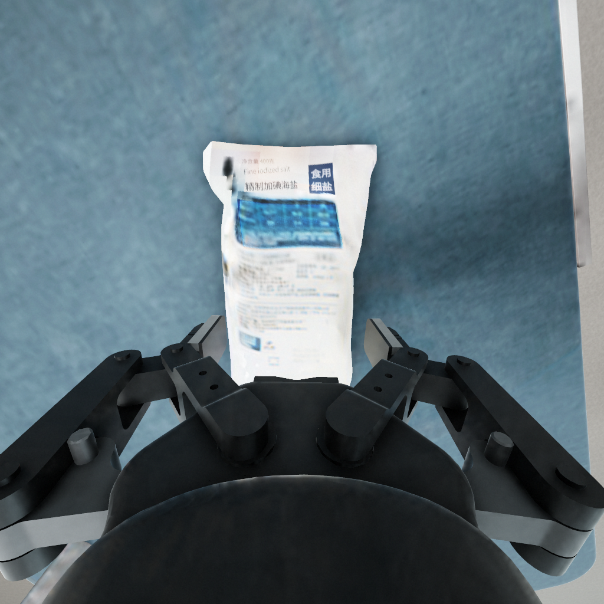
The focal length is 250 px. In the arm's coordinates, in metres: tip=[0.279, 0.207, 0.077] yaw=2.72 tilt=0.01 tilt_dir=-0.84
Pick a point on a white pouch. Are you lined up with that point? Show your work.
White pouch: at (303, 211)
Where the gripper would land: (296, 323)
Error right in the picture ≈ 0.003 m
Error up in the picture ≈ 0.069 m
Picture right, in the arm's axes = (cos(yaw), sin(yaw)) = (cos(2.72), sin(2.72)) = (-0.912, 0.409)
Picture up, in the arm's axes = (-sin(yaw), cos(yaw)) = (-0.409, -0.912)
Move = error right · picture right + error up · picture up = 0.003 · (-0.912, 0.409) + 0.069 · (-0.409, -0.912) = (-0.031, -0.062) m
New position = tip + move = (0.279, 0.207) + (-0.031, -0.062) = (0.248, 0.145) m
Length of the move = √((-0.031)² + (-0.062)²) = 0.069 m
Lined up (within 0.02 m)? 0.069 ≥ 0.02, so no
